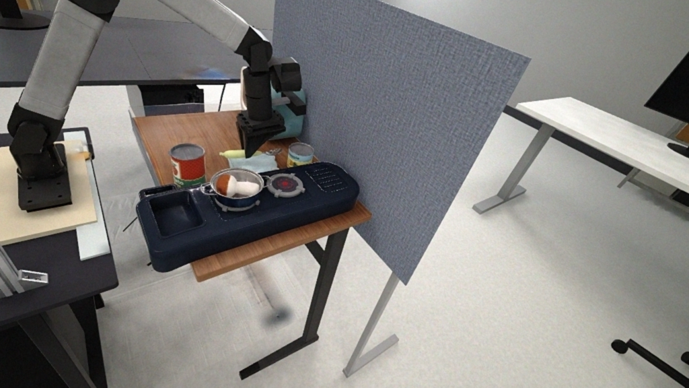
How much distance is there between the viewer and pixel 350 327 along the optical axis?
1.25m

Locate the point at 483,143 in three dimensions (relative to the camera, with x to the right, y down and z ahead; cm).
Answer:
(22.5, -8.2, 50.3)

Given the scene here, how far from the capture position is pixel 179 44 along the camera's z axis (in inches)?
49.88

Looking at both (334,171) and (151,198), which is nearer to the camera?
(151,198)

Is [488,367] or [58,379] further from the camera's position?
[488,367]

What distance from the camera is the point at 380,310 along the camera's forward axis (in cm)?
84.5

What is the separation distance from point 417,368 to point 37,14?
197.8cm

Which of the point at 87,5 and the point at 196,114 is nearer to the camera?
the point at 87,5

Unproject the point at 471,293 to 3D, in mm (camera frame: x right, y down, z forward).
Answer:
(623, 488, 1524)

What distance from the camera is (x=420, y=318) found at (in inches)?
53.13

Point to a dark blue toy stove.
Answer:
(315, 186)

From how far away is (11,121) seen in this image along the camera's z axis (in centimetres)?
50.7

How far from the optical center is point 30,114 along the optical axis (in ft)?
1.68

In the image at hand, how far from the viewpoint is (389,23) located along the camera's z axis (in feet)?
1.96

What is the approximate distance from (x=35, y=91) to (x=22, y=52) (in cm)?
66.0

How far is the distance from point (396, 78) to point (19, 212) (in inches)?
28.59

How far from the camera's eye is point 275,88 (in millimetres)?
692

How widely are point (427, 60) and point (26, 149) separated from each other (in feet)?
2.34
